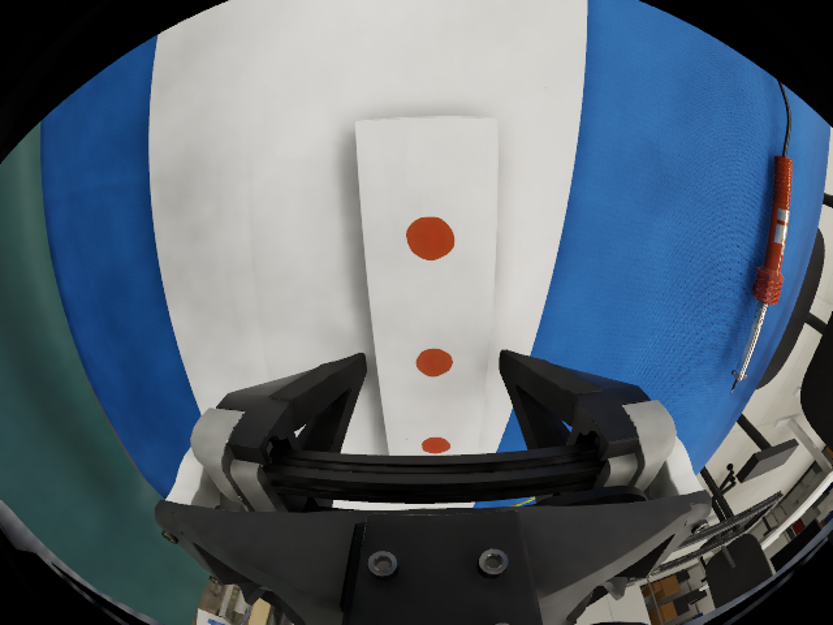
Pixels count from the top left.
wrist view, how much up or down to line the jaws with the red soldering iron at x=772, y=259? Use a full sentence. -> In end-effector coordinates, the vertical delta from the gripper's pointing axis to the red soldering iron at x=772, y=259 is 0.063 meters up.
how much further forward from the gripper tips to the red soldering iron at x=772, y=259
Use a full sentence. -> The red soldering iron at x=772, y=259 lies ahead of the gripper tips, along the gripper axis, by 0.017 meters.
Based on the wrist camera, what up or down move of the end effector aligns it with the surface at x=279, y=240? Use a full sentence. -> In the wrist camera image, the vertical offset of the surface at x=279, y=240 from the gripper's pointing line is 0.056 meters up.
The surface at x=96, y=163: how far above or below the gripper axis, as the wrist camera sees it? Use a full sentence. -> From the hand camera's perspective, the surface at x=96, y=163 is offset from the gripper centerline by 0.123 meters up.
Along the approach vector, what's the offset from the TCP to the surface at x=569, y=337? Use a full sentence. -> The axial distance from the jaws to the surface at x=569, y=337 is 0.032 meters.
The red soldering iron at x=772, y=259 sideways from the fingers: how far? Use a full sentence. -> The side-to-side move that centers the gripper on the red soldering iron at x=772, y=259 is 0.254 meters right.
